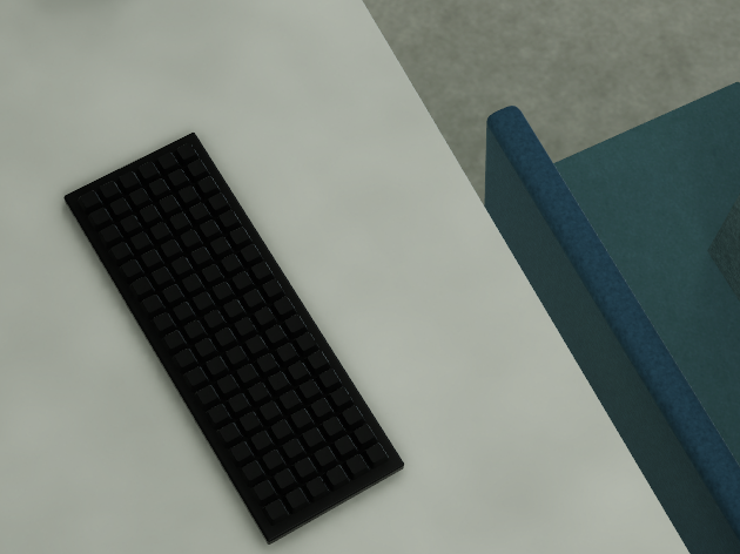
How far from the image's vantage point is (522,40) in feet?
8.060

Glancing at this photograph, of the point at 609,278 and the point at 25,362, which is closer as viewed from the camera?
the point at 25,362

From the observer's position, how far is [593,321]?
63.56 inches

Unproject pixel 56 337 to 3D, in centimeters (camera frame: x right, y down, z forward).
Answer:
(-26.6, 5.1, 147.0)

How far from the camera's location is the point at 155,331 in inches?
57.59

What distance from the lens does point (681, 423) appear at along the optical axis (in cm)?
152.2

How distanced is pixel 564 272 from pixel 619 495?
10.78 inches

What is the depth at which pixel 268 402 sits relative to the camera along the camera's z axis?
4.731ft

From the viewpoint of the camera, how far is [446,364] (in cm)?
147.6

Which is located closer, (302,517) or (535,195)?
(302,517)

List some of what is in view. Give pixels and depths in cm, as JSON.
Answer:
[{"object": "black keyboard", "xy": [213, 286], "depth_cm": 148.2}]

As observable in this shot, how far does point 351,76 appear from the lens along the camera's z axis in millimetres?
1587

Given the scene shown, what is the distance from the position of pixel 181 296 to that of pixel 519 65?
1086 millimetres

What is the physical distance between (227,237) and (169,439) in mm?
186

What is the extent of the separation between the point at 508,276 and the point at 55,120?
428 mm

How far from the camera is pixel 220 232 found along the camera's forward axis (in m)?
1.498

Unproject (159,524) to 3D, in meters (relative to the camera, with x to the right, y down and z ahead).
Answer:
(-0.171, 0.201, 1.408)

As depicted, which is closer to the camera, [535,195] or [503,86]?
[535,195]
